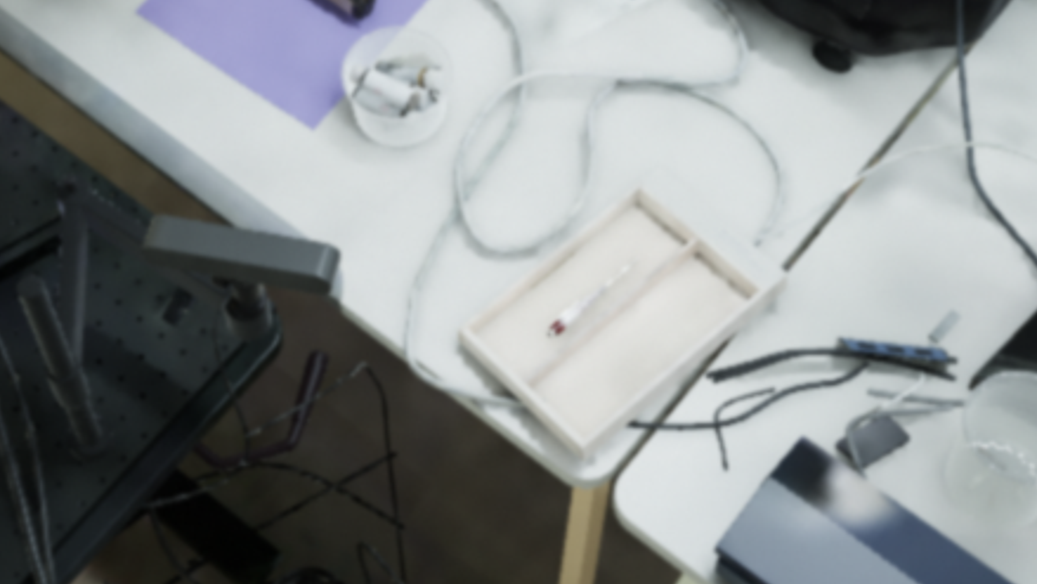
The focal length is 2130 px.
0.25 m wide hole, the light wooden tray near (660, 315) pass or not
Yes or no? Yes.
Let me know the length of the light wooden tray near (660, 315). Answer in a sentence. Measured end to end, the light wooden tray near (660, 315) is approximately 0.29 m.
Compute the depth of the light wooden tray near (660, 315) in camera coordinates. Answer in a sentence. From the lens, the light wooden tray near (660, 315) is about 2.14 m away.
